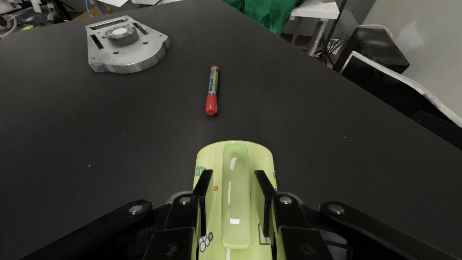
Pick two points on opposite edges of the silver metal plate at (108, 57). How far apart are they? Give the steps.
Actual size: about 19.2 cm
Opposite edges: (87, 48), (169, 39)
Size in pixels = sqrt((169 - 87)^2 + (48 - 39)^2) = 82 px
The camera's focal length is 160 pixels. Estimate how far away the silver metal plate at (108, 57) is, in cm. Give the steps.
Depth = focal length * actual size / size in pixels = 160 * 19.2 / 82 = 37.5 cm
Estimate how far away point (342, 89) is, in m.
0.316
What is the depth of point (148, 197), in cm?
20.2
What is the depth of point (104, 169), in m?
0.224
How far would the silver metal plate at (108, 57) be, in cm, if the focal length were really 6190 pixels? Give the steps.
Depth = focal length * actual size / size in pixels = 6190 * 19.2 / 82 = 1449.4 cm
